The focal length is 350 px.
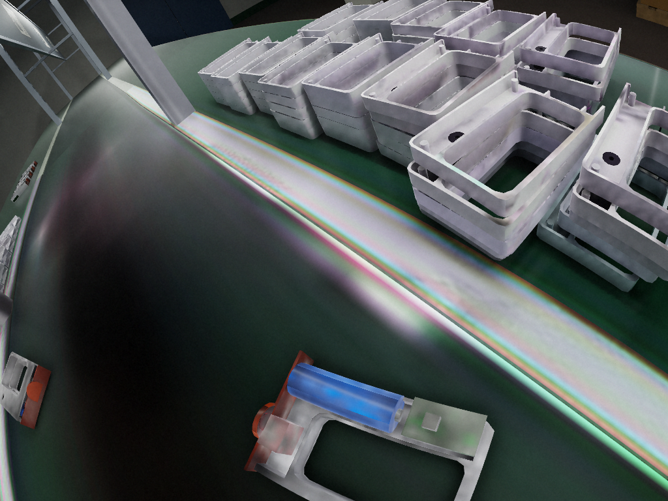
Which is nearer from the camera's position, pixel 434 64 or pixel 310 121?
pixel 434 64

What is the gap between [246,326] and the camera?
0.681 ft

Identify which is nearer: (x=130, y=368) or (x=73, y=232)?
(x=130, y=368)

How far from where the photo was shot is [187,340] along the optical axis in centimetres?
21.8

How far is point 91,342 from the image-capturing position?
10.14 inches

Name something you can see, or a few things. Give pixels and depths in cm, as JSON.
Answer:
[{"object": "white blue assembly", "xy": [376, 408], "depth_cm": 13.3}, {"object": "white conveyor rail", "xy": [438, 264], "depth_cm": 18.2}]

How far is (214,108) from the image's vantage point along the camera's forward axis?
1.466ft

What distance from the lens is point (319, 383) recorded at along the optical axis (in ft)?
0.486

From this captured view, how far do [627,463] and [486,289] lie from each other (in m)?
0.113

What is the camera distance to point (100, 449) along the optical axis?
0.187m

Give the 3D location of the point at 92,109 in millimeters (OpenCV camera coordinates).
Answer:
(-1065, -622, 1184)

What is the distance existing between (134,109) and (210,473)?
84.1 cm

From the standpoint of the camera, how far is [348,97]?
0.725 ft

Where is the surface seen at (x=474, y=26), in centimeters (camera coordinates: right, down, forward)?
(11.8, -18.8, 23.3)

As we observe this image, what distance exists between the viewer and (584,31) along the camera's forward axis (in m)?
0.191

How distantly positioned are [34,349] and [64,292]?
0.083m

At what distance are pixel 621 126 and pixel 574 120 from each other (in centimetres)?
3.0

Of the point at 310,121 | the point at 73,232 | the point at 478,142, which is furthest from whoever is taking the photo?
the point at 73,232
